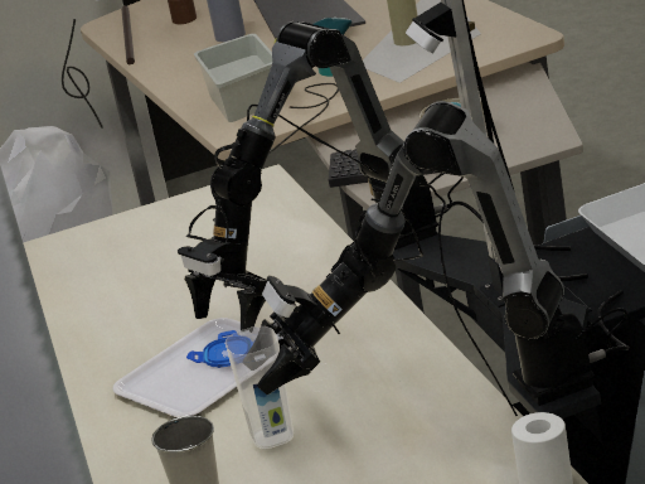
Determine whether pixel (217,299) or the clear container seen at (251,351) is closer to the camera.
1. the clear container seen at (251,351)
2. pixel (217,299)
Answer: 1.
distance camera pixel (107,417)
1. 6.15 m
2. 4.16 m
3. 2.81 m
Answer: 3.
In three-dimensional space, how far apart are the silver metal cup seen at (184,461) and pixel (607,325)?
1. 1.32 m
2. 0.72 m
Answer: 2.
